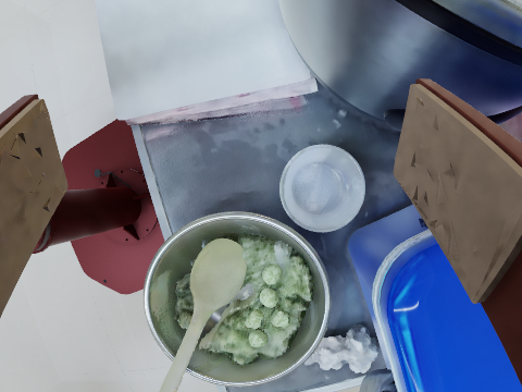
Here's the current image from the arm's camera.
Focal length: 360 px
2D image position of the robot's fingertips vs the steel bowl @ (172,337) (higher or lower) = Higher.
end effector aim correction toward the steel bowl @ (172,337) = Left by 5.7 cm and down by 36.4 cm.
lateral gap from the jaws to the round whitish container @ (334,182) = Right by 14.8 cm.
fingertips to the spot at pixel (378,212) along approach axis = 27.0 cm.
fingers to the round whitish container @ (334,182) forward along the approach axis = 30.1 cm.
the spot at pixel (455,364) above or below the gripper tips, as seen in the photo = Below.
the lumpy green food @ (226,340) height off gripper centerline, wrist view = Down by 37.2 cm.
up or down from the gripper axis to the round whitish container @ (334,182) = Down.
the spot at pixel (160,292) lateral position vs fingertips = Left by 7.2 cm.
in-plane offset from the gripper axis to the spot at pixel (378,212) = Right by 20.9 cm and down by 24.8 cm.
